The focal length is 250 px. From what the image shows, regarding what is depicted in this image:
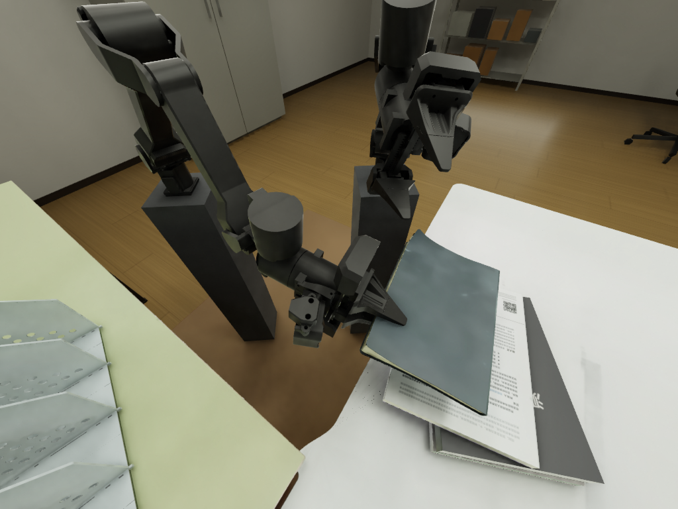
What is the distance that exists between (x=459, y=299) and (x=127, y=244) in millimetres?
1947

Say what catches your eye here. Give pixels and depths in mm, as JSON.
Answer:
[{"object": "dark blue-grey book", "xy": [435, 287], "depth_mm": 350}]

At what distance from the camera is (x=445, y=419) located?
31.7 centimetres

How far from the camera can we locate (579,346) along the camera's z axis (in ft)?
1.413

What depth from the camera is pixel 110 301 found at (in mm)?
481

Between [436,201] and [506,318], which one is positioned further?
[436,201]

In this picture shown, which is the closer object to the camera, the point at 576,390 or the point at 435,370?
the point at 435,370

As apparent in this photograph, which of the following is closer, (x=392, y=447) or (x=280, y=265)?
(x=280, y=265)

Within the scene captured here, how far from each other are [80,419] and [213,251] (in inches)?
16.60

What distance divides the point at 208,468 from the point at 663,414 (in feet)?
2.141

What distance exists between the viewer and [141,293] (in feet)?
4.357

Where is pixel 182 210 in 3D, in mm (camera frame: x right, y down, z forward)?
(-362, -102, 568)

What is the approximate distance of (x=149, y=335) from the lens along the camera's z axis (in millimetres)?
436

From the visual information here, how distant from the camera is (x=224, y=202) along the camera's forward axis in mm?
315

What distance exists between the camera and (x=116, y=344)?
0.425m

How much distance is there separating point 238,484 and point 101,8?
552 millimetres

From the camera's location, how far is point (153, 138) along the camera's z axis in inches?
17.40

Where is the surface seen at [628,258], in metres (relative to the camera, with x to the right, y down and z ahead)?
(0.660, 0.010, 0.560)
